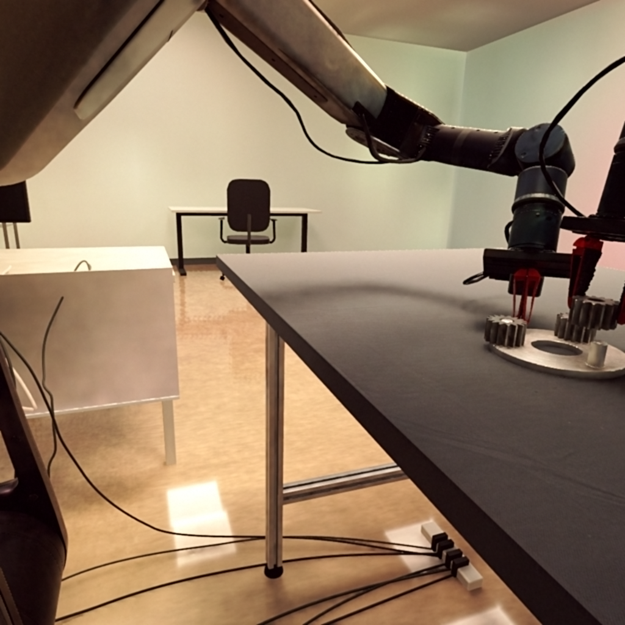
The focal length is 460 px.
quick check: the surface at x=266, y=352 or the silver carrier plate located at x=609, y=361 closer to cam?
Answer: silver carrier plate located at x=609, y=361
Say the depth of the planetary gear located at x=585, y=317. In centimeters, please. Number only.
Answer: 45.0
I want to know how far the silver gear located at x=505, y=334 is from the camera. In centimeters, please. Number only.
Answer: 50.2
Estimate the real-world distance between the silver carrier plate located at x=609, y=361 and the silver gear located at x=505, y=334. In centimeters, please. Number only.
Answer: 10.2
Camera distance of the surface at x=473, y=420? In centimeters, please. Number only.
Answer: 35.9
